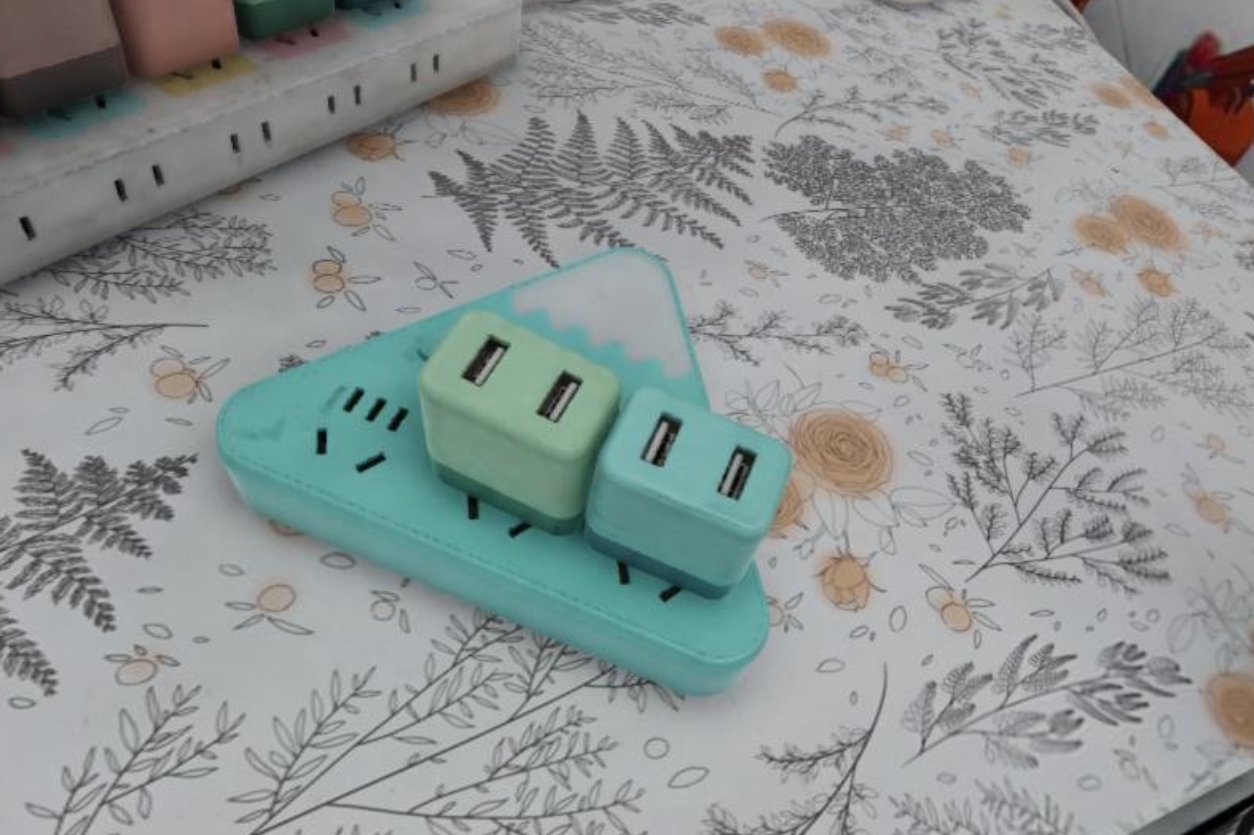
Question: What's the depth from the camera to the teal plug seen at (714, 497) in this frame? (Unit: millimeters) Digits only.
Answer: 186

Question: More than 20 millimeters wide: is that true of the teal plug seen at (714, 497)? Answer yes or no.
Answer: Yes

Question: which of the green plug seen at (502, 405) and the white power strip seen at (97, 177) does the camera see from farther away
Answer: white power strip

